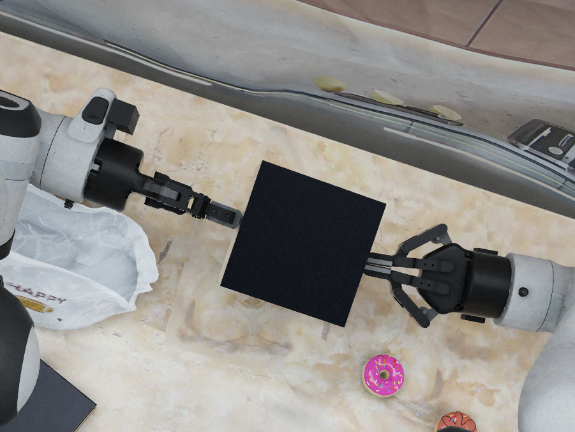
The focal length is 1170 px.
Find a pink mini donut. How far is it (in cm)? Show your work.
Location: (388, 388)
Endpoints: (367, 360), (398, 390)
Apparent size = sqrt((398 - 367)**2 + (390 - 360)**2) = 43 px
True size ~ 5.5 cm
Distance = focal length * true size / apparent size = 1170 * 5.5 / 43 = 149.7 cm
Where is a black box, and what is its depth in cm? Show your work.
Location: (306, 252)
Endpoints: (280, 306), (322, 181)
Apparent size = sqrt((322 - 280)**2 + (306 - 181)**2) = 132 px
True size ~ 14.4 cm
Distance = focal length * true size / apparent size = 1170 * 14.4 / 132 = 127.6 cm
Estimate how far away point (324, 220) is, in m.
1.285
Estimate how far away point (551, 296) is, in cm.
135.1
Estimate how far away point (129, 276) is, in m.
1.487
